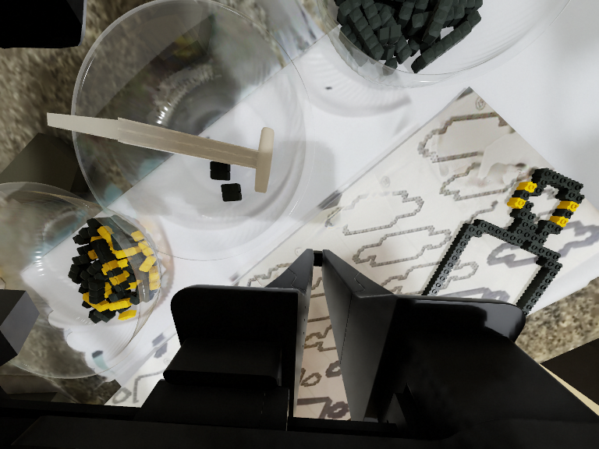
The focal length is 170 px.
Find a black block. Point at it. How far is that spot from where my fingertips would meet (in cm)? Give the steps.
Where the fingertips would meet: at (316, 258), depth ≈ 11.3 cm
Black block: at (395, 49), depth ≈ 13.7 cm
Forward = object depth - fingertip depth = 13.7 - 11.3 = 2.4 cm
Right of the fingertips ≈ 6.5 cm
Down from the fingertips ≈ -15.8 cm
Straight-line distance = √(forward² + right² + down²) = √(2.4² + 6.5² + (-15.8)²) = 17.3 cm
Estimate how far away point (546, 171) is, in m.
0.147
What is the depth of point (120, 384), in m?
0.209
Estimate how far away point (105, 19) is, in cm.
15.1
